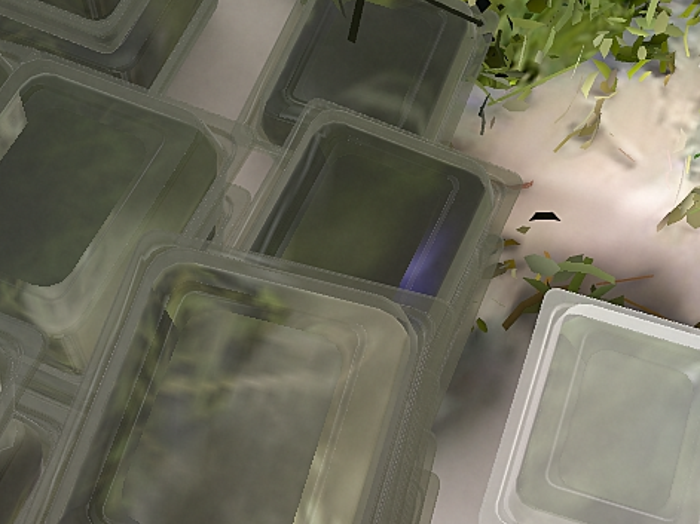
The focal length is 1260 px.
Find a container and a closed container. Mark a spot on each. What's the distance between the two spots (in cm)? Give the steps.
Container: at (645, 475), depth ≈ 57.2 cm
Closed container: at (254, 419), depth ≈ 38.2 cm
Gap in the image plane ≈ 15.5 cm
Depth gap = 57.2 − 38.2 = 19.0 cm
Total distance = √(gap in the image plane² + depth gap²) = √(15.5² + 19.0²) = 24.5 cm
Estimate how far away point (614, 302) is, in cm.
64.9
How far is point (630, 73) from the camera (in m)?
0.739
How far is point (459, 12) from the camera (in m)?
0.676
